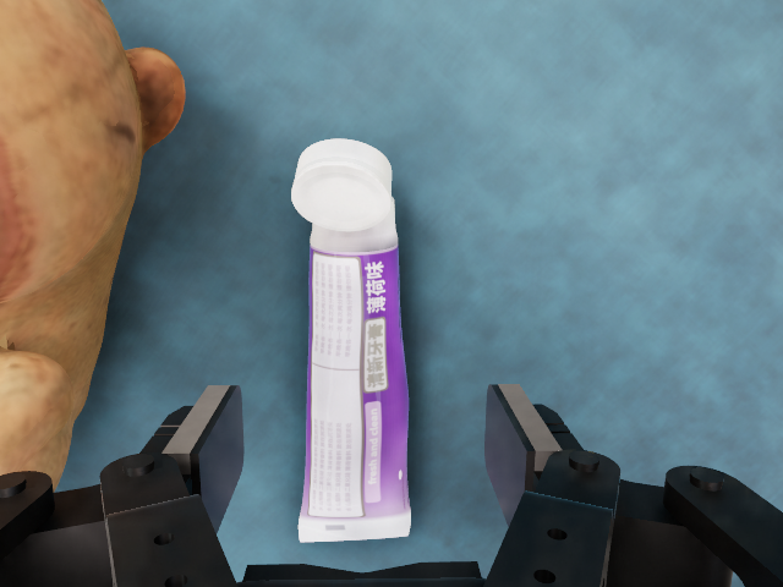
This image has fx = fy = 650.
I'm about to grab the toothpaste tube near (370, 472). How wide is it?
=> 40 mm.
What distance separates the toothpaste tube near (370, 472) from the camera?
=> 262 mm.
